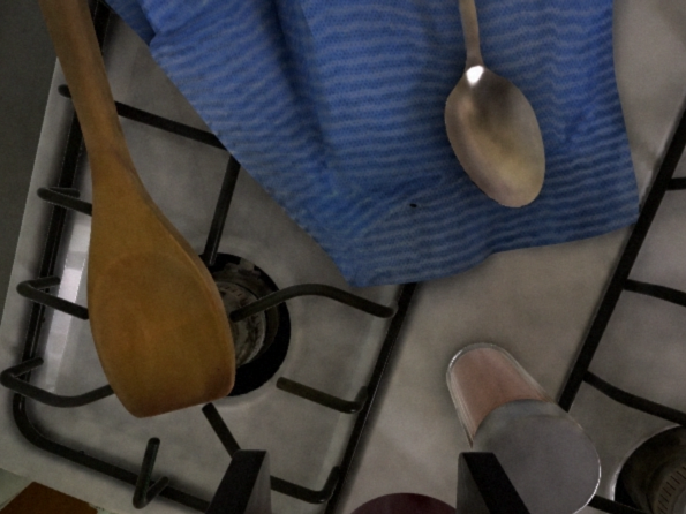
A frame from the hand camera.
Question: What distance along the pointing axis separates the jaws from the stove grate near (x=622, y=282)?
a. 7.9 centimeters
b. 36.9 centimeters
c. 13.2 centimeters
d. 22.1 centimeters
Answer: c. 13.2 centimeters

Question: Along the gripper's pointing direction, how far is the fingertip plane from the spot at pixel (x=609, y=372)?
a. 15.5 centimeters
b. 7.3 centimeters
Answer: a. 15.5 centimeters

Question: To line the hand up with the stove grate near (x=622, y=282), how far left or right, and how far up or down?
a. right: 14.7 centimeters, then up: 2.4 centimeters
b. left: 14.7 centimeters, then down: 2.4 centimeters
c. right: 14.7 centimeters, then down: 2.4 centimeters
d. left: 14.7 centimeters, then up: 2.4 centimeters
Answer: a. right: 14.7 centimeters, then up: 2.4 centimeters

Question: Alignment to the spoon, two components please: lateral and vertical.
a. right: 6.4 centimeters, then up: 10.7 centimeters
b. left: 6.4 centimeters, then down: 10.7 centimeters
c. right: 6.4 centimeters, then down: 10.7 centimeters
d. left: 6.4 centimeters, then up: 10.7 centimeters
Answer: a. right: 6.4 centimeters, then up: 10.7 centimeters

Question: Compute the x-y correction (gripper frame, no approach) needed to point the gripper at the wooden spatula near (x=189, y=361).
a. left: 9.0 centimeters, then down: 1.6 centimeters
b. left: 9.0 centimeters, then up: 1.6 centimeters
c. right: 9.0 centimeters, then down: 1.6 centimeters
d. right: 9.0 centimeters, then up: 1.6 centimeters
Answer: a. left: 9.0 centimeters, then down: 1.6 centimeters

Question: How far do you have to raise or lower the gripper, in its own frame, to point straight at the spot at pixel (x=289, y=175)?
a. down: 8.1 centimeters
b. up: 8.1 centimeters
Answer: b. up: 8.1 centimeters

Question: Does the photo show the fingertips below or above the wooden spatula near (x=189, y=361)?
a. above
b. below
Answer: b. below

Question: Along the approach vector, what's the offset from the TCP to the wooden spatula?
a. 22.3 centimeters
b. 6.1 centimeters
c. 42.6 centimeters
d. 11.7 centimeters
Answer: d. 11.7 centimeters

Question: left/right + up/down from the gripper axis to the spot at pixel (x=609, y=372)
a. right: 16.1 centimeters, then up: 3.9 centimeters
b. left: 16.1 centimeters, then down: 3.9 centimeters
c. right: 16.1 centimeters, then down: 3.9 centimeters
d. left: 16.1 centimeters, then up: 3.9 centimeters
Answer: c. right: 16.1 centimeters, then down: 3.9 centimeters

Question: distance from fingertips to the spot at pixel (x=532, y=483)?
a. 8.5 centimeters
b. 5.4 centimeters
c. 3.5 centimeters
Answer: a. 8.5 centimeters

